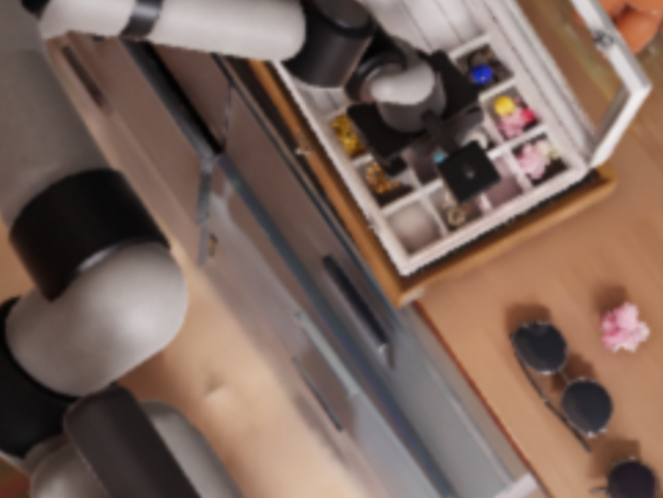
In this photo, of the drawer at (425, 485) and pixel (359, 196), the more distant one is the drawer at (425, 485).
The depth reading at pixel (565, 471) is 1.7 m.
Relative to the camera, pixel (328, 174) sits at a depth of 1.7 m.
